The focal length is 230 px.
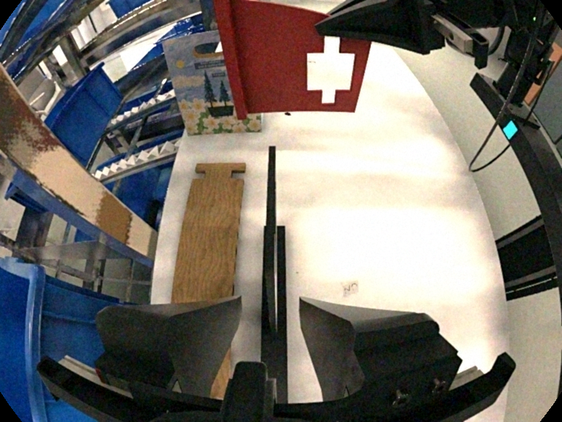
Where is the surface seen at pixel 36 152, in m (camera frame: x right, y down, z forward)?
(-0.162, -0.039, 0.086)

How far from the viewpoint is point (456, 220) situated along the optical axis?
27.2 cm

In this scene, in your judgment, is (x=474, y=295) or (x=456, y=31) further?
(x=474, y=295)

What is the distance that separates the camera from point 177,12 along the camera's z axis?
0.543 metres

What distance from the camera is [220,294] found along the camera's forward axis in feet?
0.736

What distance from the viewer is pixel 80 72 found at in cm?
59.1

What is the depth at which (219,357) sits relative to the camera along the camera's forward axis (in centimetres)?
8.7

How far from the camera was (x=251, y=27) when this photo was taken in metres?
0.137

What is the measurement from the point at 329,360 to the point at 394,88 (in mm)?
513

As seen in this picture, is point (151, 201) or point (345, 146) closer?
point (345, 146)

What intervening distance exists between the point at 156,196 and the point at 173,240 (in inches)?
30.43

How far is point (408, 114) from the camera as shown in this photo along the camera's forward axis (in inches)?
14.43

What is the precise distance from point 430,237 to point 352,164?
14.9 cm

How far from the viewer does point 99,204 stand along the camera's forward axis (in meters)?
0.161

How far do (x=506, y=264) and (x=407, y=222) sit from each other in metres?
0.501

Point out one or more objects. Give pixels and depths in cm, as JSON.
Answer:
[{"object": "black flat bracket", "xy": [271, 294], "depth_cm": 13.0}, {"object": "board", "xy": [215, 236], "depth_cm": 25.3}]

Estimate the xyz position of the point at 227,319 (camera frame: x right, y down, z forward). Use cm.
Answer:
(-2.6, 5.2, 10.0)

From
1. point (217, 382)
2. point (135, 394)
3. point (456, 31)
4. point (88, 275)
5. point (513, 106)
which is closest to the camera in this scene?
point (135, 394)
